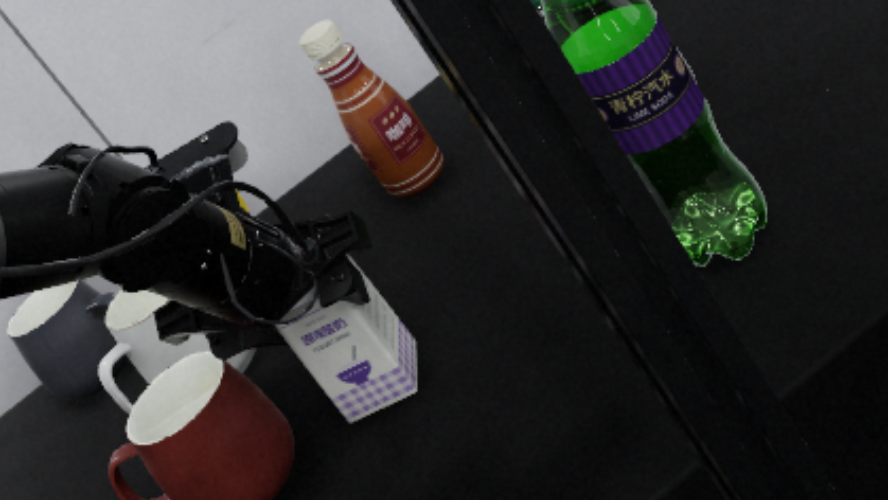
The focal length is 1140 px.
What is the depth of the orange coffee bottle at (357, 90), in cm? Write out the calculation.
True span ≈ 16.7 cm
Endpoints: (314, 25), (424, 190)
Span in pixels = √((424 - 314)² + (190 - 25)²) = 198 px
Depth = focal length · true span / span in pixels = 1140 · 16.7 / 198 = 96.2 cm
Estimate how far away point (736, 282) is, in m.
0.66
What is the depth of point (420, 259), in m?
0.88
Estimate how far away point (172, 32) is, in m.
1.07
